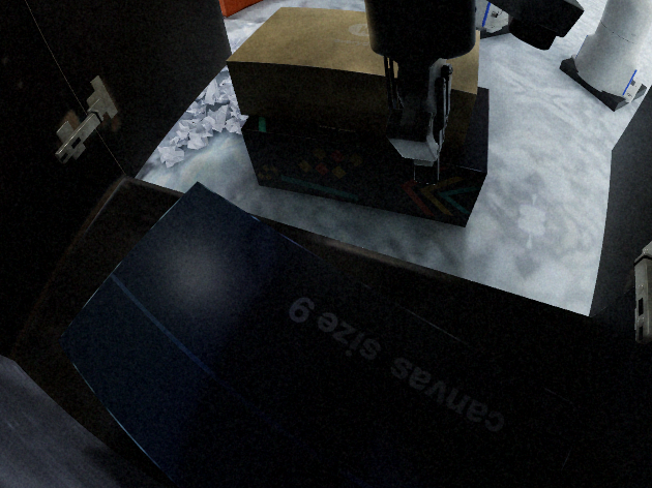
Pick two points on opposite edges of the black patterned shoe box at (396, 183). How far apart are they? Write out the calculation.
Actual size ≈ 30.4 cm
Endpoints: (248, 153), (477, 200)
Size in pixels = √((477 - 248)² + (200 - 153)²) = 234 px
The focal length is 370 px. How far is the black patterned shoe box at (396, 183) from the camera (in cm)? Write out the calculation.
Distance = focal length · actual size / size in pixels = 370 · 30.4 / 234 = 48.1 cm
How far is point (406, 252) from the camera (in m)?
0.47
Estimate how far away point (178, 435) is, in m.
0.17
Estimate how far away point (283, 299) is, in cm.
21.3
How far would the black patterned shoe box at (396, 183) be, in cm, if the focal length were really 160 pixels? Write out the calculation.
Distance = focal length · actual size / size in pixels = 160 · 30.4 / 234 = 20.8 cm
